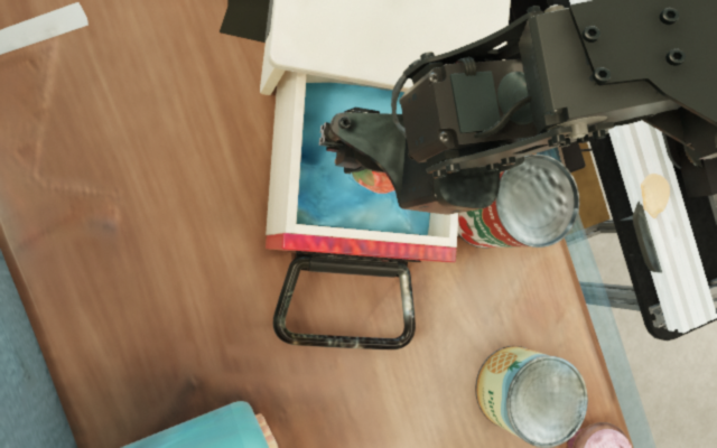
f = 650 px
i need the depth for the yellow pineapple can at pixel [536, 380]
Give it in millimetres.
466 mm
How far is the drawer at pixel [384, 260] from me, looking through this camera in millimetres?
428 mm
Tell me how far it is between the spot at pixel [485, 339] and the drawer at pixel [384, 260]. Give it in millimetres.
136 mm
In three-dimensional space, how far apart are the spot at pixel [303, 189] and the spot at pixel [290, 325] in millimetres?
104 mm
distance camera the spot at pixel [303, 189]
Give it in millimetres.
433 mm
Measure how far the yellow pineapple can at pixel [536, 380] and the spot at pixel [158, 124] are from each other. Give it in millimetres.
323 mm
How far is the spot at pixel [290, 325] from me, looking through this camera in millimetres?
471 mm
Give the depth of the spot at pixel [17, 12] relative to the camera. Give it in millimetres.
430 mm
